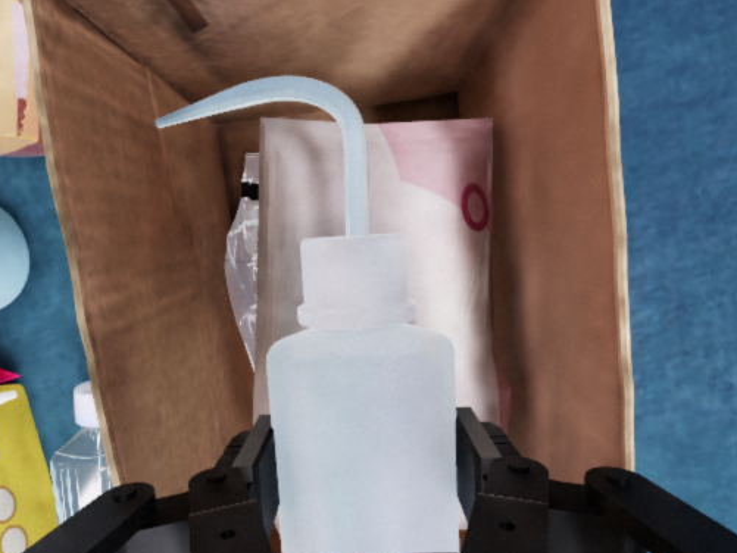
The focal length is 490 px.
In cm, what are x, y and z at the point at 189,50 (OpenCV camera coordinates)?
(-6.2, -7.7, 17.0)

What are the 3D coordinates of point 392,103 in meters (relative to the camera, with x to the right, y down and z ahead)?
(0.012, -0.090, 0.264)

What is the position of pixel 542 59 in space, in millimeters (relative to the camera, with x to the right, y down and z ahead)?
(49, -61, 147)

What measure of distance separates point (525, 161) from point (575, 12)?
0.05 m

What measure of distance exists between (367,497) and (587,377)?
7.0 cm

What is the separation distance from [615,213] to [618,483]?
0.06 m

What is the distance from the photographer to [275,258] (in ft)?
0.60

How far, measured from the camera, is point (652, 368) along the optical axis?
284 millimetres

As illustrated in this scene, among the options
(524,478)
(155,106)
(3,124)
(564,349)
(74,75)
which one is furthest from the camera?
(3,124)

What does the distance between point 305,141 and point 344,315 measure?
86mm

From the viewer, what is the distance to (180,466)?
0.525 feet

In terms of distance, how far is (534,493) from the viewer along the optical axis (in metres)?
0.10

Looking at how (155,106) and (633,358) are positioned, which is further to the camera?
(633,358)

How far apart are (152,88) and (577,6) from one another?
0.461 feet

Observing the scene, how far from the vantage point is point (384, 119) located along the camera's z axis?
0.26 metres

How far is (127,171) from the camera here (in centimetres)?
15.2

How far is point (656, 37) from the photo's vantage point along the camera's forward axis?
266mm

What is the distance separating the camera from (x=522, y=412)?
205mm

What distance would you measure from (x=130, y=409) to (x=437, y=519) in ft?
0.30

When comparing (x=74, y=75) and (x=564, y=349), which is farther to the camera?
(x=564, y=349)

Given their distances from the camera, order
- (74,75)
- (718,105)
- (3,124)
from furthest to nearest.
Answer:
(718,105), (3,124), (74,75)

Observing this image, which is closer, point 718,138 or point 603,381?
point 603,381

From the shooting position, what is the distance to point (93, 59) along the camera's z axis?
0.14m
